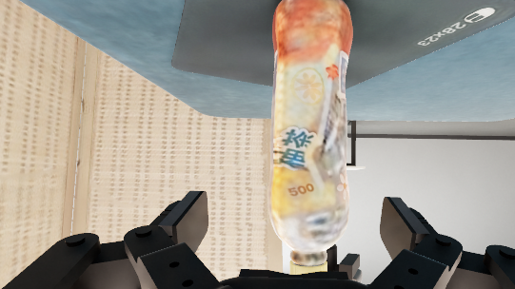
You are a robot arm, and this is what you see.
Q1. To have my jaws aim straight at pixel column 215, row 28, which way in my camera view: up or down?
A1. Needs to go up.

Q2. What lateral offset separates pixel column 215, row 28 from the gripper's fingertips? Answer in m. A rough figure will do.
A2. Should be 0.08 m to the left.

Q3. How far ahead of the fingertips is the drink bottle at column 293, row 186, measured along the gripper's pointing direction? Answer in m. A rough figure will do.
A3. The drink bottle at column 293, row 186 is 0.05 m ahead.

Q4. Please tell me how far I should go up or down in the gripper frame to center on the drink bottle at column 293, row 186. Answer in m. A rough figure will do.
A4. Go 0.01 m down.

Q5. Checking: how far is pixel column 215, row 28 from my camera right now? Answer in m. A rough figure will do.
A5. Somewhere near 0.28 m.

